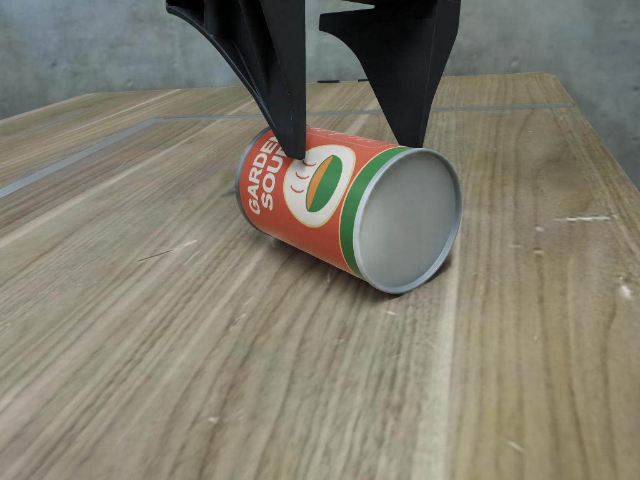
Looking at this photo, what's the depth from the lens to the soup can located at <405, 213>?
approximately 26.4 centimeters
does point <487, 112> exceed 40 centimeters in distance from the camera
yes
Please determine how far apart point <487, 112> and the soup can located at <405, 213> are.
approximately 39.0 centimeters
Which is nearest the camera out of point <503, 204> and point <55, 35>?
point <503, 204>
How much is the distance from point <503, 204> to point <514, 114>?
approximately 26.0 centimeters
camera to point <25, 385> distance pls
approximately 23.2 centimeters
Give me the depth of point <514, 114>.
approximately 59.4 centimeters
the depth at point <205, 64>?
approximately 92.9 centimeters
